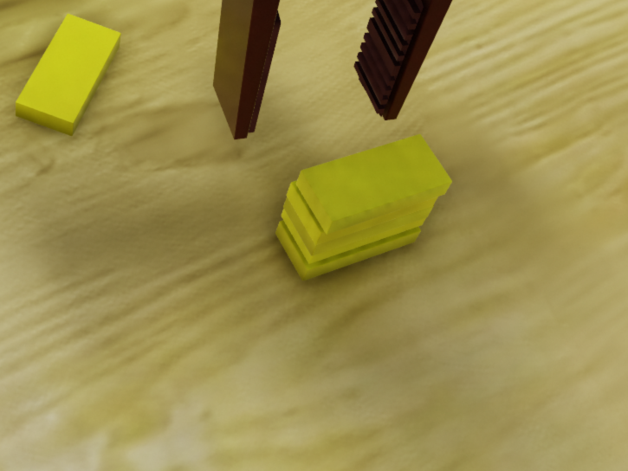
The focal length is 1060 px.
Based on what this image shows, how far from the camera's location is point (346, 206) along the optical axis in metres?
0.320

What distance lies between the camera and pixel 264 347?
0.331 meters

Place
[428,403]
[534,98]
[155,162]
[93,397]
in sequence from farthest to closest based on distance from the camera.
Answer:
1. [534,98]
2. [155,162]
3. [428,403]
4. [93,397]

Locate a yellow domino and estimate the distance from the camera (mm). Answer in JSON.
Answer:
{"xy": [375, 177], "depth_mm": 329}

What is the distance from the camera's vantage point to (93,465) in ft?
0.976

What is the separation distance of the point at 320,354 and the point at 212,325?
0.035 meters

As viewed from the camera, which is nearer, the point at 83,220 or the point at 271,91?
the point at 83,220

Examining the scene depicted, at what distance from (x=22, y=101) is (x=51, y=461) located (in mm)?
123

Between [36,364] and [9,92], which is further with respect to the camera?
[9,92]

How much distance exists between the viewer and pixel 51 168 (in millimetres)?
348

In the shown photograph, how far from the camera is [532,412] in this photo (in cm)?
34.1

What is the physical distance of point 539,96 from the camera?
42.2cm

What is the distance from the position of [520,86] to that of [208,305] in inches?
6.52

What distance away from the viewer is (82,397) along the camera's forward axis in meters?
0.308

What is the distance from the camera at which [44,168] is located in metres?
0.348

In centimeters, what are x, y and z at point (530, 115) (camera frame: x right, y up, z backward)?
(8.4, 4.7, -41.5)

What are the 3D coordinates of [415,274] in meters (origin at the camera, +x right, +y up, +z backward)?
(0.034, -0.013, -0.360)

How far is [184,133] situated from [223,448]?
0.116 metres
